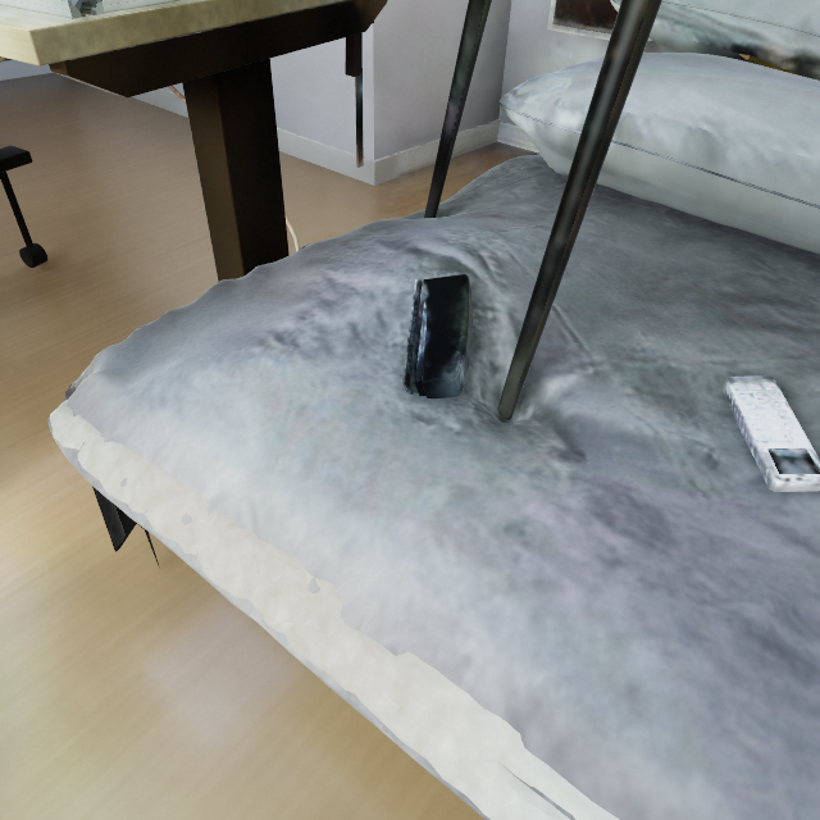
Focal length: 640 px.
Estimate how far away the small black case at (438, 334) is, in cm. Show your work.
True span ≈ 6.4 cm
Opposite edges: (408, 331), (471, 339)
Span in pixels = sqrt((471 - 408)^2 + (339 - 331)^2) = 64 px
Distance from the camera = focal length * true span / span in pixels = 640 * 6.4 / 64 = 64.0 cm
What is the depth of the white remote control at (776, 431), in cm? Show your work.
True span ≈ 4.7 cm
Opposite edges: (748, 446), (797, 422)
Span in pixels = sqrt((797 - 748)^2 + (446 - 422)^2) = 55 px
Distance from the camera = focal length * true span / span in pixels = 640 * 4.7 / 55 = 54.7 cm
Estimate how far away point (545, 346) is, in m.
0.672
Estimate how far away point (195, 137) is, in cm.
86.8
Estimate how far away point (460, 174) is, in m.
2.438
